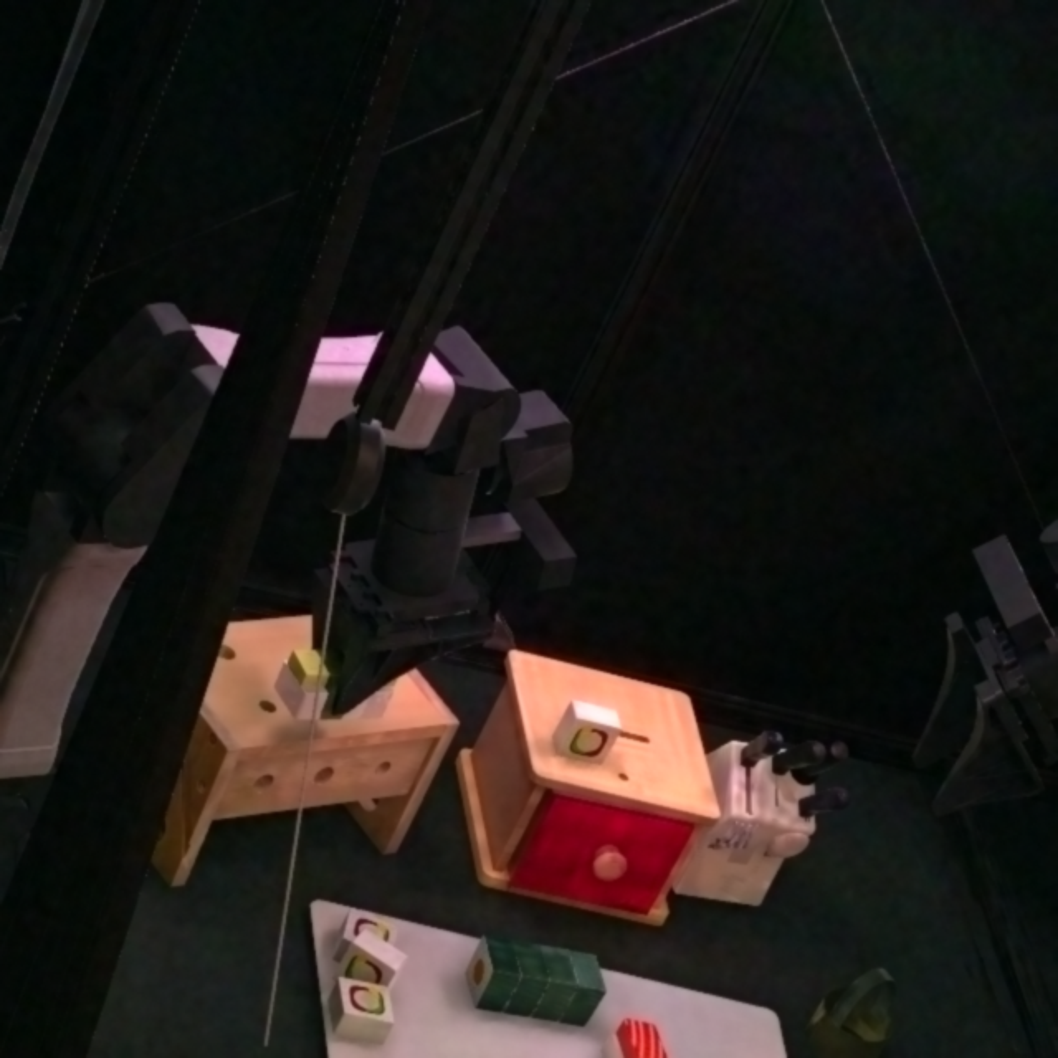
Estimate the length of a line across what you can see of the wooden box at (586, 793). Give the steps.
Physical size ≈ 18.6 cm
Endpoints: (559, 904), (616, 674)
Size in the image = √((616 - 559)² + (904 - 674)²) = 237 px
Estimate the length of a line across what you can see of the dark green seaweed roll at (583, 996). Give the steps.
Physical size ≈ 5.1 cm
Endpoints: (579, 1026), (590, 953)
Size in the image = √((590 - 579)² + (1026 - 953)²) = 74 px
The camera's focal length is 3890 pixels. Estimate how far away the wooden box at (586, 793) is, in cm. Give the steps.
Depth = focal length × physical size / size in the image = 3890 × 18.6 / 237 = 305.3 cm
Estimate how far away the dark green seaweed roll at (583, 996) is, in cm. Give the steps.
Depth = focal length × physical size / size in the image = 3890 × 5.1 / 74 = 268.1 cm
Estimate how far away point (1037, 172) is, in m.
2.903
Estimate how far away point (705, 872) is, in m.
2.911
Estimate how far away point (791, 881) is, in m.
3.004
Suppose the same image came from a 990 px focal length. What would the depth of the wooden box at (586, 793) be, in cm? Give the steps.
Depth = focal length × physical size / size in the image = 990 × 18.6 / 237 = 77.7 cm
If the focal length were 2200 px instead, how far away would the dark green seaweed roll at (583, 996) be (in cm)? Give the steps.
Depth = focal length × physical size / size in the image = 2200 × 5.1 / 74 = 151.6 cm
